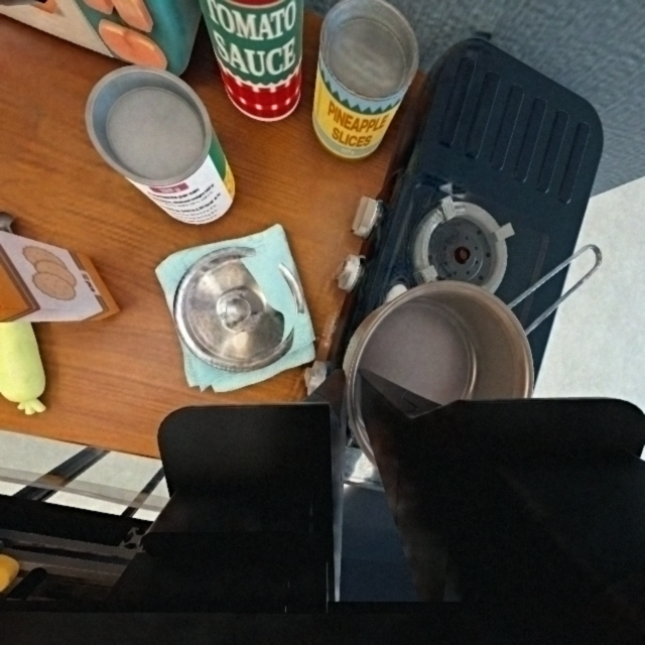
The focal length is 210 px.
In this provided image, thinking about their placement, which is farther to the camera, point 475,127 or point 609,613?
point 475,127

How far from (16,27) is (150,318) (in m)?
0.230

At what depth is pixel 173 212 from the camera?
0.519ft

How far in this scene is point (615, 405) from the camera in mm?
32

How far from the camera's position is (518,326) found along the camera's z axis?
0.337ft

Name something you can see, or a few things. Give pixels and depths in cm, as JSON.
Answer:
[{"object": "silver saucepan lid", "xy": [216, 304], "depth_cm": 16.6}, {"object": "folded light blue cloth", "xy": [267, 273], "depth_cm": 17.0}]

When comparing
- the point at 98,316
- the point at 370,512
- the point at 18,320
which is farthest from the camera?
the point at 370,512

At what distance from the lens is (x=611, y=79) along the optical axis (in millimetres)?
180

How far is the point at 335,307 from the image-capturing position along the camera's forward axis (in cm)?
19.8

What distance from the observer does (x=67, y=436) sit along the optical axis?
169mm

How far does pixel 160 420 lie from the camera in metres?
0.179

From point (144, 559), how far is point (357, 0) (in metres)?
0.271

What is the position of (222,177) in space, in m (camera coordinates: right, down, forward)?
(-0.072, -0.104, 0.152)

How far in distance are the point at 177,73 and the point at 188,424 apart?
0.844 ft

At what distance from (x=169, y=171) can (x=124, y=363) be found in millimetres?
150

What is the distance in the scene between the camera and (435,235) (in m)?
0.165

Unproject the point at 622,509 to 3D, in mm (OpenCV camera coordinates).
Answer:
(36, 23, 25)

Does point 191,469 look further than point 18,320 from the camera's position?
No
